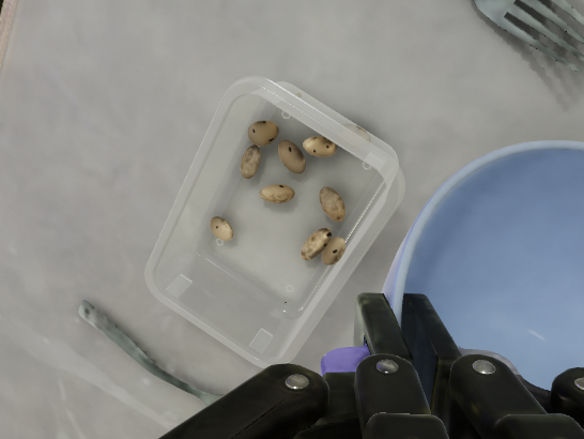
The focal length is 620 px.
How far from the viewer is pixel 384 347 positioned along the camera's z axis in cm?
13.5

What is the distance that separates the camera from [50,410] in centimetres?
53.6

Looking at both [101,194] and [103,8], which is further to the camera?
[101,194]

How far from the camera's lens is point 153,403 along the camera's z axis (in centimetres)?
48.9

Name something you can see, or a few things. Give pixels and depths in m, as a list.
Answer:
- silver spoon (90, 309): 0.467 m

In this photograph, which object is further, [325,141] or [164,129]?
[164,129]

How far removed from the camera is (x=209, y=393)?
455mm

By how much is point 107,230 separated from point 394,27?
0.798ft

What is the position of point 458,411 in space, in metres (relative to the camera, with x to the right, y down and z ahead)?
(0.033, 0.038, 0.123)

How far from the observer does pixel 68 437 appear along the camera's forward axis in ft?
1.780

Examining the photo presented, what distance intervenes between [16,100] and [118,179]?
8.8cm

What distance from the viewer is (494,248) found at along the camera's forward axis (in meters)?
0.232

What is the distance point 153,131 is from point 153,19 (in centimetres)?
6.9

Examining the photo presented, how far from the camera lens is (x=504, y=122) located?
316mm

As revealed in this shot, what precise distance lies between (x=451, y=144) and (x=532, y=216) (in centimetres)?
11.2

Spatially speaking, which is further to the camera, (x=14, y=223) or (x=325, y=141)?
(x=14, y=223)

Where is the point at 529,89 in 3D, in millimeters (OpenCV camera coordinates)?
(119, -65, 306)

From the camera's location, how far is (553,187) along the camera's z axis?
21.5 cm
